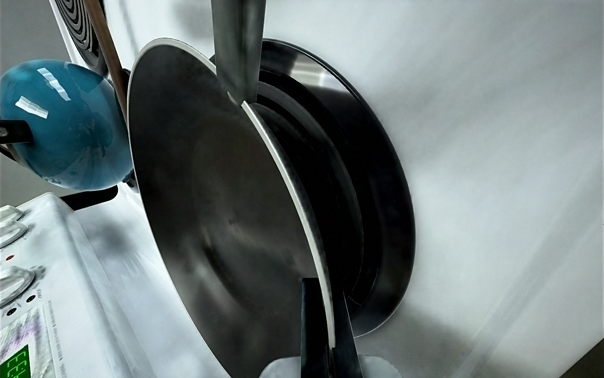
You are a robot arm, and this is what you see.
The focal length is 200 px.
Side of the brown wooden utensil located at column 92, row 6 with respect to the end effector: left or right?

Left

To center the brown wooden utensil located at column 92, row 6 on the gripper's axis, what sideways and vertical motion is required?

Left by 21.3 centimetres, then up by 15.7 centimetres

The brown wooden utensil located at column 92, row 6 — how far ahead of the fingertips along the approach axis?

About 19.5 centimetres

